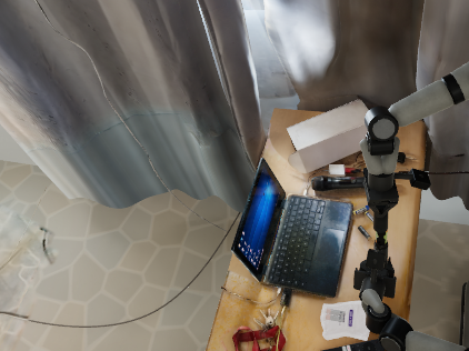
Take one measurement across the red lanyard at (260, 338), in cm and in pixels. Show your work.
True span ≈ 12.4 cm
Edges: (232, 338), (277, 338)
Span in pixels = 277 - 232 = 45 px
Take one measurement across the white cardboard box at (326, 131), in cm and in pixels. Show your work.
True span ≈ 15.8 cm
Edges: (319, 114), (338, 159)
Span in pixels = √((338 - 319)² + (159 - 114)²) = 49 px
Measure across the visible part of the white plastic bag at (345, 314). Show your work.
True span ≈ 9.0 cm
Edges: (345, 302), (345, 336)
Span in pixels = 336 - 302 = 34 px
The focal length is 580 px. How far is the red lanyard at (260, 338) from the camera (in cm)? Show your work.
Depth = focal length × true span / span in pixels = 580 × 12.4 / 45 = 159.8 cm
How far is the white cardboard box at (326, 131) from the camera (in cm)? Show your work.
Depth = focal length × true span / span in pixels = 580 × 15.8 / 49 = 187.0 cm
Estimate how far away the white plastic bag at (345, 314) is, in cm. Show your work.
Depth = focal length × true span / span in pixels = 580 × 9.0 / 34 = 153.5 cm
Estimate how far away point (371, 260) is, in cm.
138.6
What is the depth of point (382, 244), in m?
1.450
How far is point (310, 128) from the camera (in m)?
1.843
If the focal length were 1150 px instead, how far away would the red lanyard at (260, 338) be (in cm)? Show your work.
Depth = focal length × true span / span in pixels = 1150 × 12.4 / 45 = 316.9 cm
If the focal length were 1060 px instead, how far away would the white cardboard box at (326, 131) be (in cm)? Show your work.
Depth = focal length × true span / span in pixels = 1060 × 15.8 / 49 = 341.8 cm
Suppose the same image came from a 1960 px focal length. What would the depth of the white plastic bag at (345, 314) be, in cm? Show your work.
Depth = focal length × true span / span in pixels = 1960 × 9.0 / 34 = 518.8 cm
